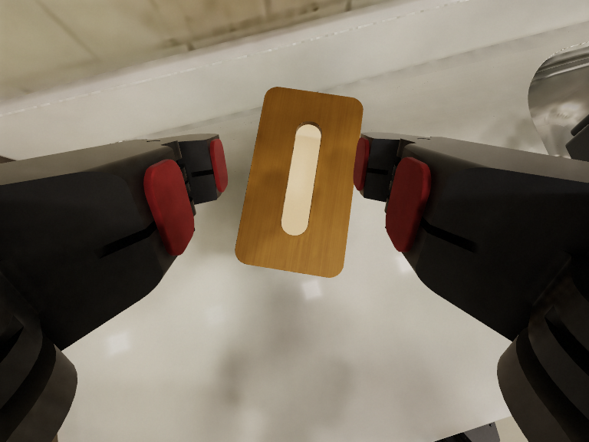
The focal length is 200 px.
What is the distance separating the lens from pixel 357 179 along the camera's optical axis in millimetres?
144

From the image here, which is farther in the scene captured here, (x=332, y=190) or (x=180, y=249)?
(x=332, y=190)

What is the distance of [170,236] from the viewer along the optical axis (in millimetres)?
71

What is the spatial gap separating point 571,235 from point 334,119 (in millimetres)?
244

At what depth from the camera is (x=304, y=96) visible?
25.1 cm

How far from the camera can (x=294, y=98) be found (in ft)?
0.82

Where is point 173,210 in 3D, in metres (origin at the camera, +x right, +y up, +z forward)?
(-0.045, 0.004, 0.075)

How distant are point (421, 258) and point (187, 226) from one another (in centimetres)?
9.1

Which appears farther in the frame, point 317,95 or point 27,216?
point 317,95

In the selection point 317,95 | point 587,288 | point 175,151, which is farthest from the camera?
point 317,95

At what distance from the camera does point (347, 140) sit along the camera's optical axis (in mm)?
244

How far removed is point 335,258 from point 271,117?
186 mm

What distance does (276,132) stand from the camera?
0.805 ft

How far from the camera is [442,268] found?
62mm

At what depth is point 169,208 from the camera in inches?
2.83

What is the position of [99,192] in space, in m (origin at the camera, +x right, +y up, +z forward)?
(-0.048, 0.007, 0.050)

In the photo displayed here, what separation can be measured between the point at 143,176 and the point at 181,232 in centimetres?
2.5
